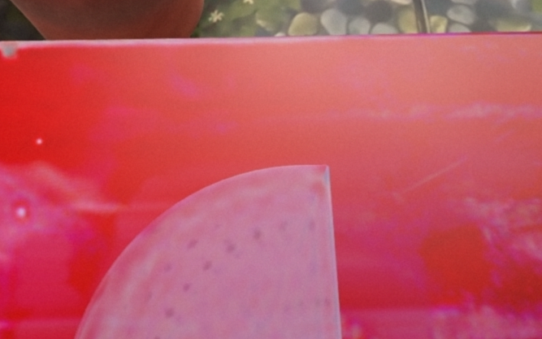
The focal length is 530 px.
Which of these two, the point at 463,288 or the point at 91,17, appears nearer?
the point at 463,288

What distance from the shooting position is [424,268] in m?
0.197

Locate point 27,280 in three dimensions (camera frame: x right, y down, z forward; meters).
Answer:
(-0.085, 0.038, 0.176)

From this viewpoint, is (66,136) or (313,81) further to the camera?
(313,81)

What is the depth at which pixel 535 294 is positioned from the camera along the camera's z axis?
0.652 feet

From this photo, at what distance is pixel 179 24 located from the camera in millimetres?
717

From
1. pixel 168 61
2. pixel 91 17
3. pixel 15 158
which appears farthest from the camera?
pixel 91 17

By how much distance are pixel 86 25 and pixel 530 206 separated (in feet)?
1.802

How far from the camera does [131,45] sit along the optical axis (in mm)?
212

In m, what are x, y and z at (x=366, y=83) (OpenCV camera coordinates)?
(0.038, -0.034, 0.220)

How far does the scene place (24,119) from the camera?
0.196 metres

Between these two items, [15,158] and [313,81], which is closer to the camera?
[15,158]

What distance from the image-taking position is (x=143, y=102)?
20.5 cm

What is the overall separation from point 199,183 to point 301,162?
39 millimetres

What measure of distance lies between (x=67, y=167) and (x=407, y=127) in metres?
0.132

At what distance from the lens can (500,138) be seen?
0.219 metres

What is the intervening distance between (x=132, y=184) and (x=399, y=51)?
12.1 cm

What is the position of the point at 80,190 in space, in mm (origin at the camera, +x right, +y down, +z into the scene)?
(-70, 8, 189)

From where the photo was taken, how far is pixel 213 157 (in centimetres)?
20.1

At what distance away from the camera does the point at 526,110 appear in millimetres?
224

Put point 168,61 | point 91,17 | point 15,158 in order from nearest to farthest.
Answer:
point 15,158
point 168,61
point 91,17

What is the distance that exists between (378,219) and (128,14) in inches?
19.96

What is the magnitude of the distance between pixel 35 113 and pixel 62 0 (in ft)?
1.412
